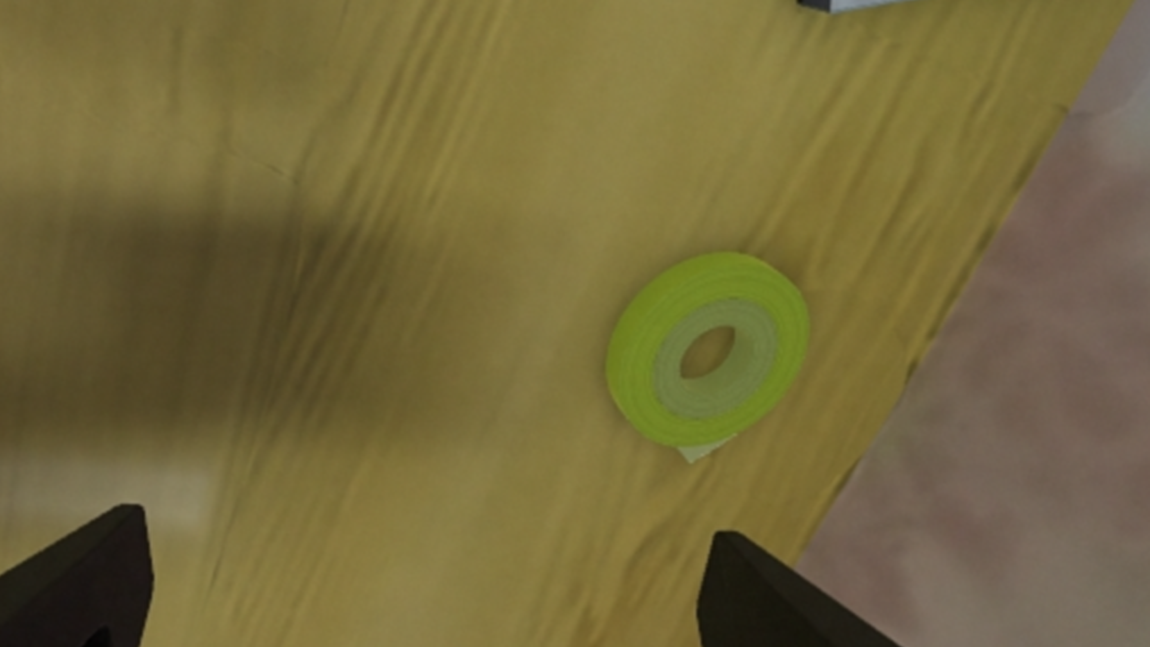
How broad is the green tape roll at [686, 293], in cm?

about 6.7 cm

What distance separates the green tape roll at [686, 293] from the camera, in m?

about 0.274 m

